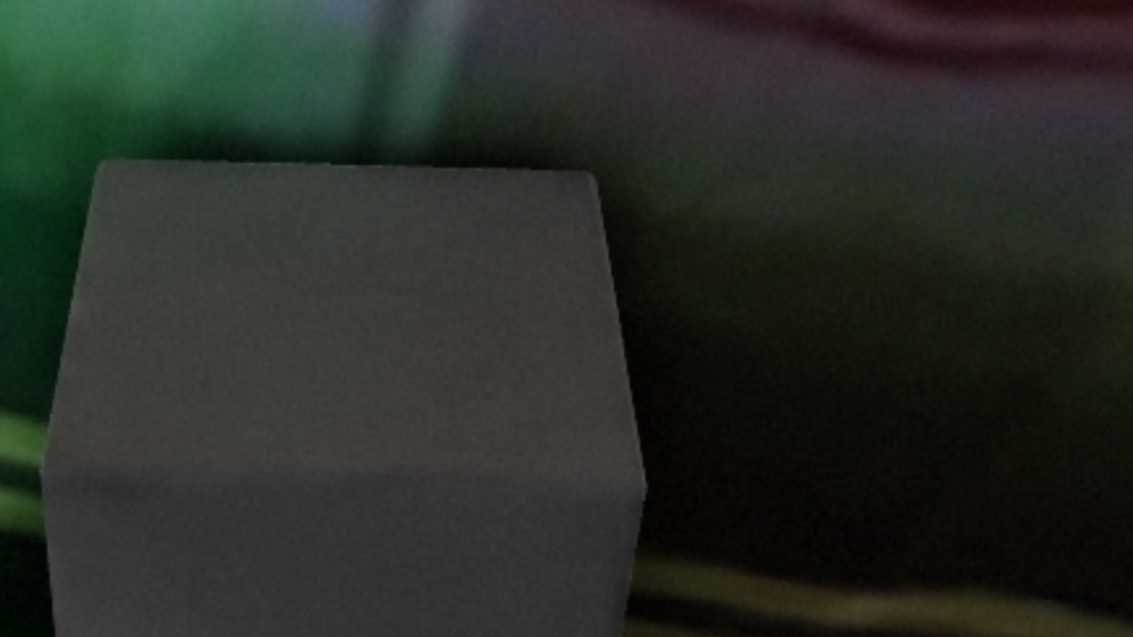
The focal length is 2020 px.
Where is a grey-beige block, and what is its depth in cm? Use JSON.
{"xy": [274, 363], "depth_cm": 9.5}
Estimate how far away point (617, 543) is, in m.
0.091
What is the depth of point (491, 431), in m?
0.092
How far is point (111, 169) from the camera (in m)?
0.108
